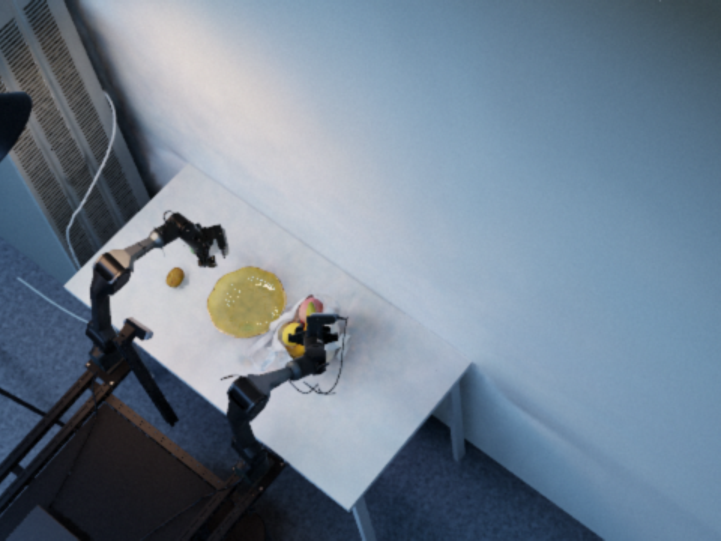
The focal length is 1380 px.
Give me the range from the camera to the white cloth bag at column 334, row 304. (Unit: meters) Answer in JSON.
Answer: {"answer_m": 4.14}
For this image, determine the depth of the amber glass plate at column 247, row 292. (Unit: meters) Answer in JSON.
Answer: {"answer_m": 4.33}
depth from camera for point column 221, row 57
(Unit: meters) Answer in JSON.
Answer: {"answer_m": 3.68}
